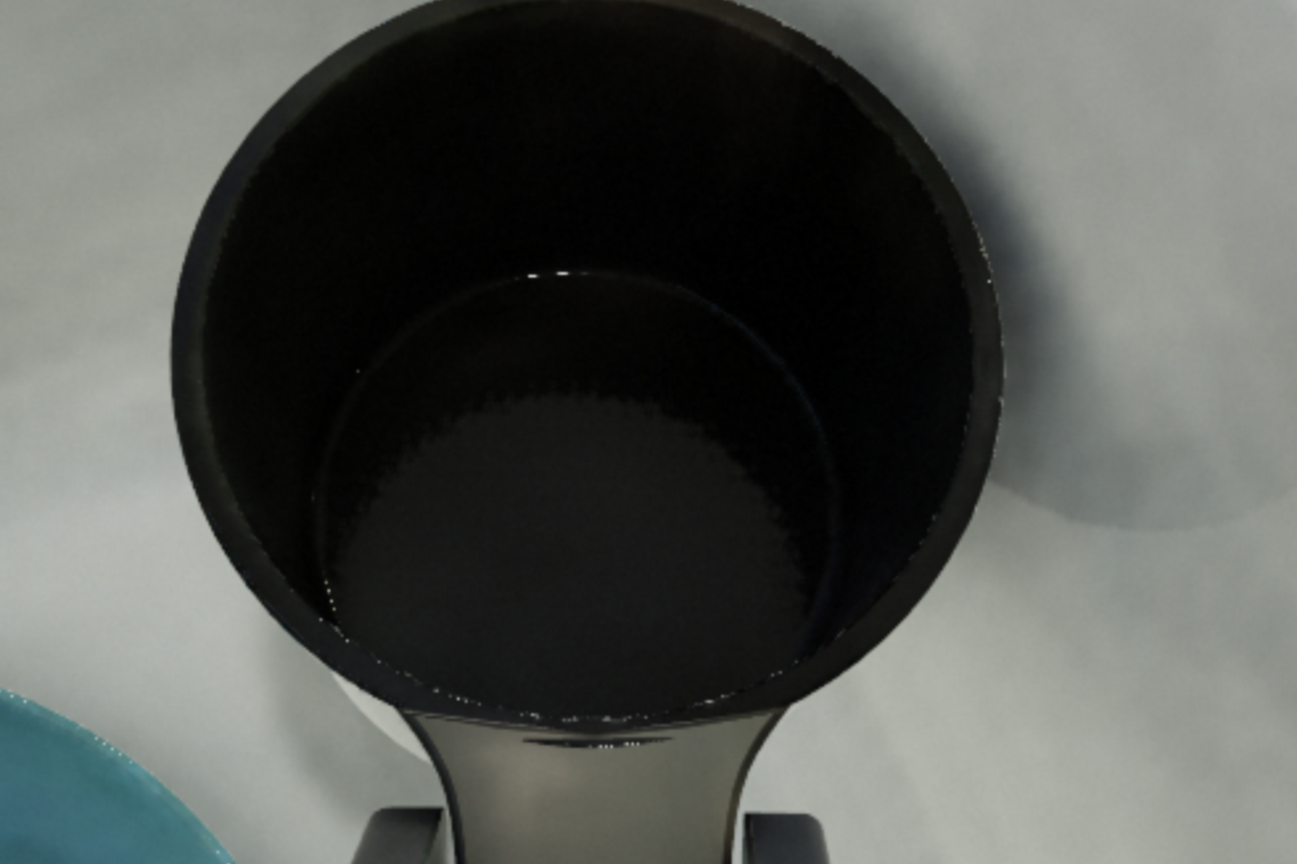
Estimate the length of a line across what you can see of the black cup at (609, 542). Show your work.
Physical size ≈ 6.7 cm
Edges: (327, 665), (1003, 372)
Apparent size = √((1003 − 327)² + (665 − 372)²) = 737 px
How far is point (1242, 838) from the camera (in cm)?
18.6
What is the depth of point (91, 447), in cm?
29.3
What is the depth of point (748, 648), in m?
0.221
